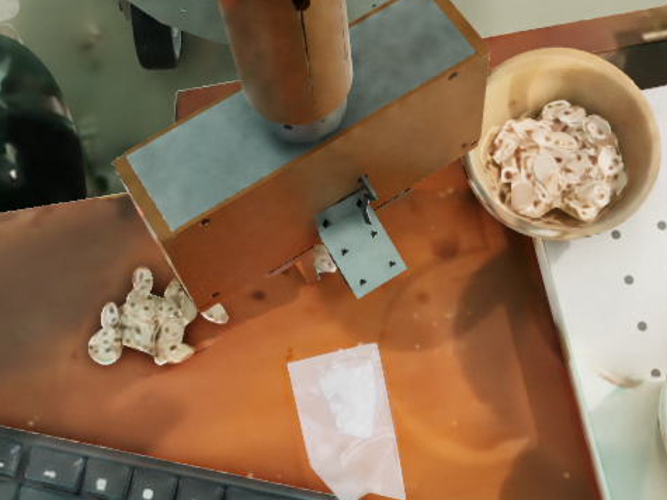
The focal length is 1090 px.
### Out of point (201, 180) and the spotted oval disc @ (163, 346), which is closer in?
Point (201, 180), by the look of it.

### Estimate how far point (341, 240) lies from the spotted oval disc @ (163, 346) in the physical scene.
Roughly 5.3 inches.

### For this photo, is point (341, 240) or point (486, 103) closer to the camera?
Looks like point (341, 240).

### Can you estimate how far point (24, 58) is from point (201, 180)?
28.4 inches

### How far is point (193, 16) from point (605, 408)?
~30.2 inches

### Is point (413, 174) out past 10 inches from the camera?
yep

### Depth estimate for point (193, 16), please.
Roughly 46.7 inches from the viewpoint.

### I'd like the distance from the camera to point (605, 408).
I'd estimate 22.1 inches.

